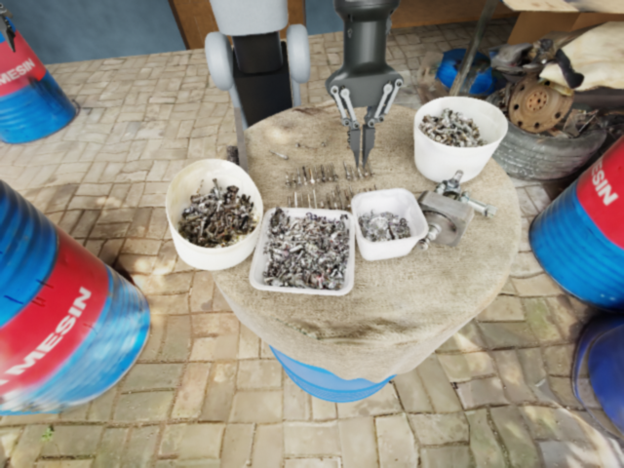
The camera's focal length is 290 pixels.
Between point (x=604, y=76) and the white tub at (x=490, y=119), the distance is 1.170 m.
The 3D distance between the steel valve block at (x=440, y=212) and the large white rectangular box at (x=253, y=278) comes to 0.289 m.
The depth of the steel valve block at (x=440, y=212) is 0.434 m.
